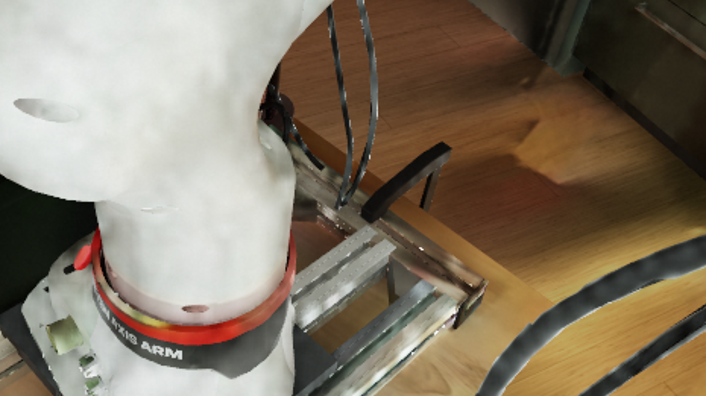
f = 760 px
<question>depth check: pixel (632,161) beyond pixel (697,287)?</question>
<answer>Yes.</answer>
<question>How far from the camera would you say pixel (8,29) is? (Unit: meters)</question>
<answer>0.23 meters.</answer>
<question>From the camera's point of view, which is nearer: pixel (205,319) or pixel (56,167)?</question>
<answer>Pixel (56,167).</answer>
